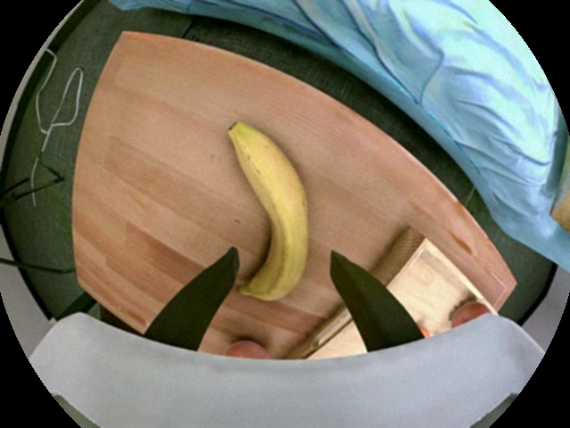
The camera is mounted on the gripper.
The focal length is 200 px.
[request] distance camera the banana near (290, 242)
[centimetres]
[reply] About 15.8cm.
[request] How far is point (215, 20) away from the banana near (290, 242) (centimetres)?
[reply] Straight line: 84.6cm.
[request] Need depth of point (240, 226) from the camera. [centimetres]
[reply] Estimated at 19.9cm.
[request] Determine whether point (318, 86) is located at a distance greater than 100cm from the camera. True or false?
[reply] false
